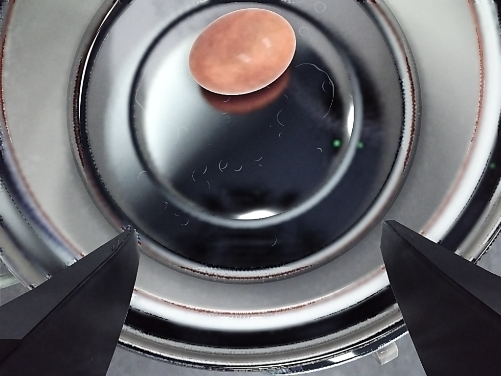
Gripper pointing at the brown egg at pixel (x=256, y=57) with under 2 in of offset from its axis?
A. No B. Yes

B

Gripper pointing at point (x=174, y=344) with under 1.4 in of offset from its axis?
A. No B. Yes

A

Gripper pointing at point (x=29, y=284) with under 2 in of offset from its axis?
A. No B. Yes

A

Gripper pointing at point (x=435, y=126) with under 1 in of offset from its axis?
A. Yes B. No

B

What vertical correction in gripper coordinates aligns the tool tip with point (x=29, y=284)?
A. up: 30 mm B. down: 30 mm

B

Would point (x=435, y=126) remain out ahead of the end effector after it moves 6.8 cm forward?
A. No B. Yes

B

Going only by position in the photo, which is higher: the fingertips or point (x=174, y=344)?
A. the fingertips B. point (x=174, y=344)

A

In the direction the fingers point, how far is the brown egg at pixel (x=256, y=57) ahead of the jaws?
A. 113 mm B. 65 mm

A

